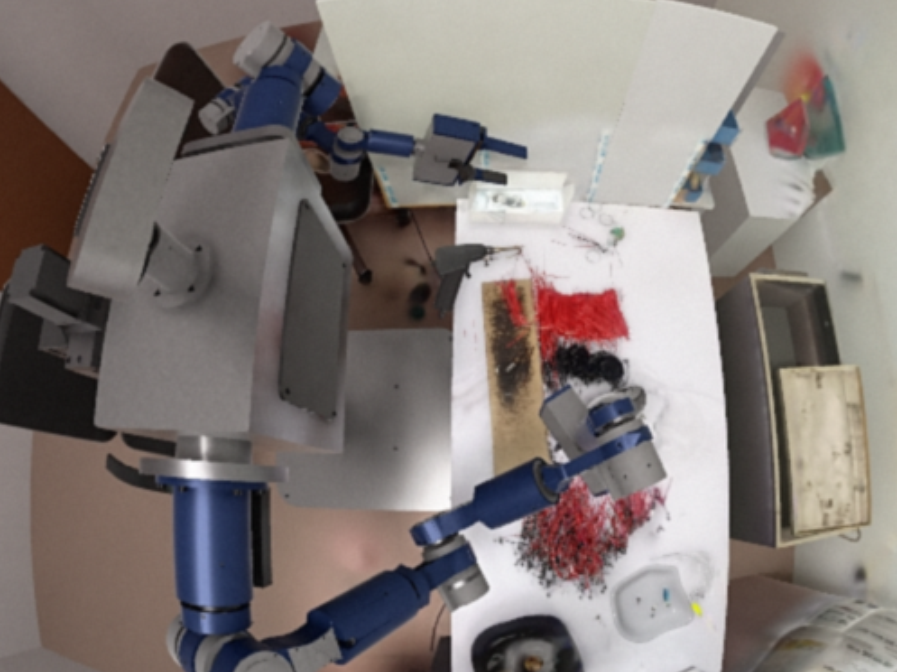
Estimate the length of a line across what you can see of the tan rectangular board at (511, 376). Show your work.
Physical size: about 11.3 cm
Edges: (487, 378), (543, 374)
Size in pixels = sqrt((543 - 487)^2 + (378 - 374)^2) = 56 px
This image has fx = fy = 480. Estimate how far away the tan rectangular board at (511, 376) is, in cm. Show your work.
Depth = focal length * physical size / size in pixels = 480 * 11.3 / 56 = 96.9 cm
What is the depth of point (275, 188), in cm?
38.6
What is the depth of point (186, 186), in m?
0.390
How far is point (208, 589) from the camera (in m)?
0.358
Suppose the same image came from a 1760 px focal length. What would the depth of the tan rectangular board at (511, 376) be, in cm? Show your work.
Depth = focal length * physical size / size in pixels = 1760 * 11.3 / 56 = 355.1 cm
